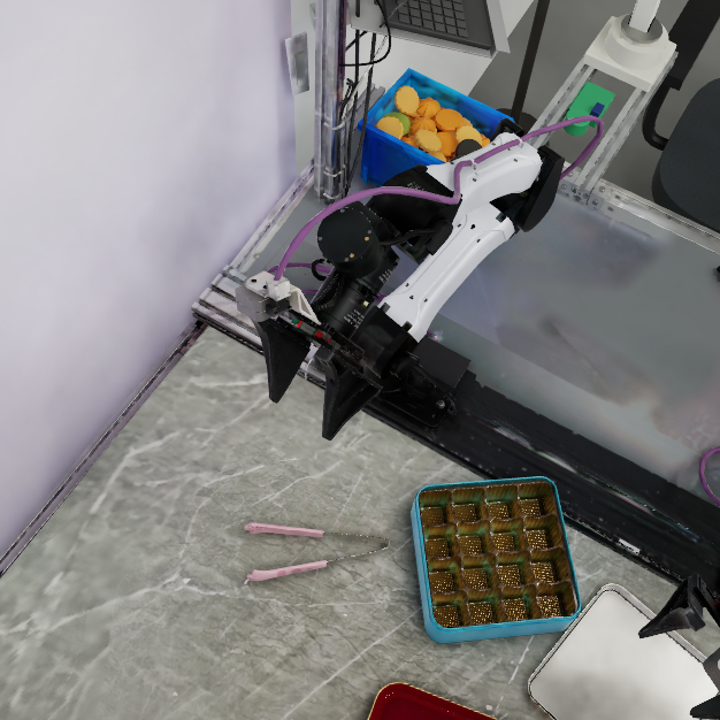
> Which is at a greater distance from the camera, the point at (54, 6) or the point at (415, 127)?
The point at (415, 127)
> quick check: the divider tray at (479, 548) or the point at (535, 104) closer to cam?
The divider tray at (479, 548)
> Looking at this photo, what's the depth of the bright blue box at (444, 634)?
1.12 m
